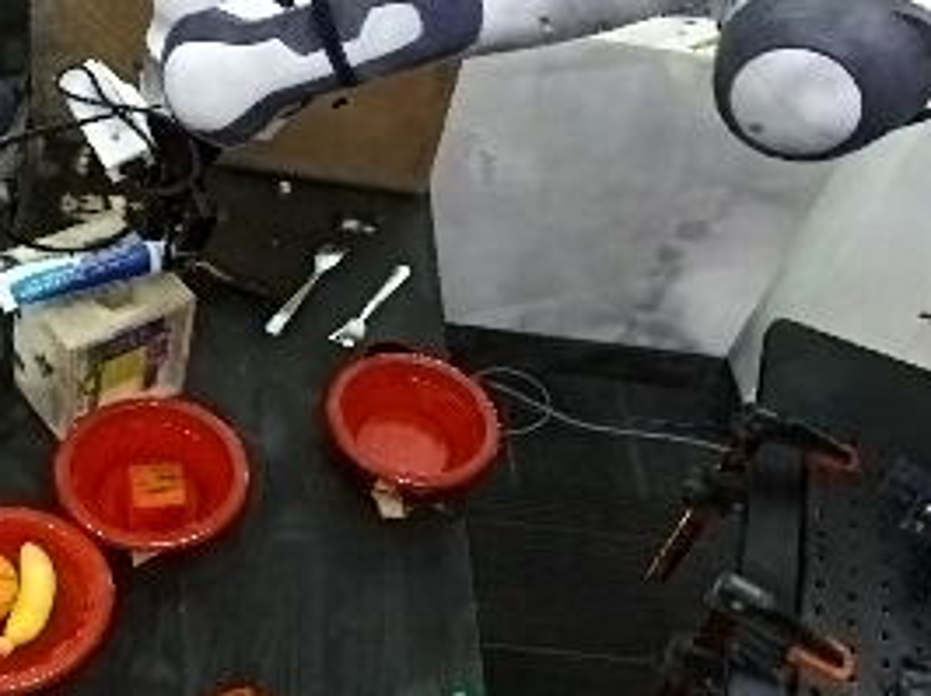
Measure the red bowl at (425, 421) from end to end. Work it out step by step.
Physical size ≈ 17.5 cm
Edge pixels: (326, 421), (496, 421)
Apparent size = 496 - 326 = 170 px
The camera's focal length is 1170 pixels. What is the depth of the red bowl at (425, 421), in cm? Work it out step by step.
Depth = focal length · physical size / apparent size = 1170 · 17.5 / 170 = 120.4 cm
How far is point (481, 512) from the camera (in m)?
2.11
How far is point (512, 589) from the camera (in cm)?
200.5
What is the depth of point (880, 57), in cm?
61.1
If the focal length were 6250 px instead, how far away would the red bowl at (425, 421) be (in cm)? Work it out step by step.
Depth = focal length · physical size / apparent size = 6250 · 17.5 / 170 = 643.4 cm
